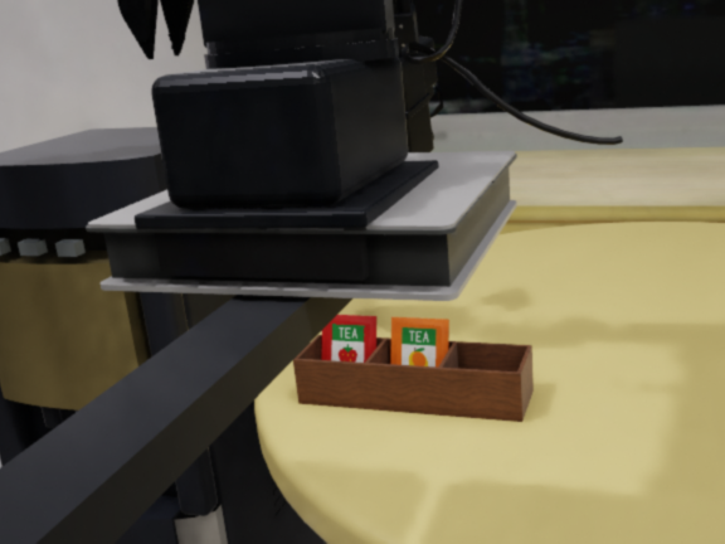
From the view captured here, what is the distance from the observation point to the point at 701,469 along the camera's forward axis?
0.681 m

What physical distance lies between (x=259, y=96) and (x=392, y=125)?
100 millimetres

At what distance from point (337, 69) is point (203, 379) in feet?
0.504

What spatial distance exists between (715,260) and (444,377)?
595mm

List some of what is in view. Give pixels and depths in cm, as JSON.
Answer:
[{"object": "tea box", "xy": [477, 387], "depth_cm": 79.2}]

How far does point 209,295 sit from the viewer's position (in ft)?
3.231

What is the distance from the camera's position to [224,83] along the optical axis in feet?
1.216

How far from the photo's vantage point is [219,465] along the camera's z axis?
1016mm

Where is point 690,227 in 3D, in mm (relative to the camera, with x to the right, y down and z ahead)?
(554, -76, 1347)

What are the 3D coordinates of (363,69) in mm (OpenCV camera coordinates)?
(0, -100, 402)

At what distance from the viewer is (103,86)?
1.632 m

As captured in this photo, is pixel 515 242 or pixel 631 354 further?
pixel 515 242

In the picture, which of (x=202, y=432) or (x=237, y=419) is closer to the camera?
(x=202, y=432)

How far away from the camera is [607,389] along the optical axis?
0.833m

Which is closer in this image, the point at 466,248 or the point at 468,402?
the point at 466,248

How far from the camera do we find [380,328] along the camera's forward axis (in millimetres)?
1053

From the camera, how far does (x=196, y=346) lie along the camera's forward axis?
1.146 ft

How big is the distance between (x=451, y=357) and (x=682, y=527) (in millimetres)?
292
